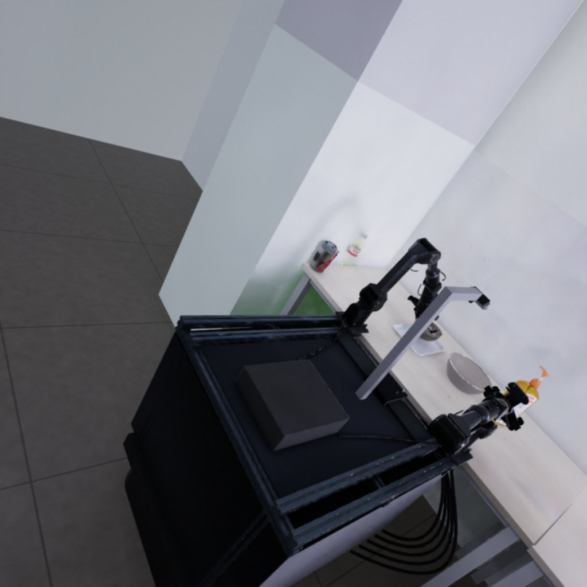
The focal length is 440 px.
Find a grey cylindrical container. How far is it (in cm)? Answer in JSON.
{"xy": [326, 255], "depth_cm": 204.4}
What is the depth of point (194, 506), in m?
1.249
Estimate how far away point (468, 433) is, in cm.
120.0
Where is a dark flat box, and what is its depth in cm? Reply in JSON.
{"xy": [272, 394], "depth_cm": 118.2}
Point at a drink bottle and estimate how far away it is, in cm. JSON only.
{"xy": [352, 253], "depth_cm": 219.9}
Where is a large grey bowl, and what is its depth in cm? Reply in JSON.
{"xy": [472, 379], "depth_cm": 196.6}
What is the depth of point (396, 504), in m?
1.373
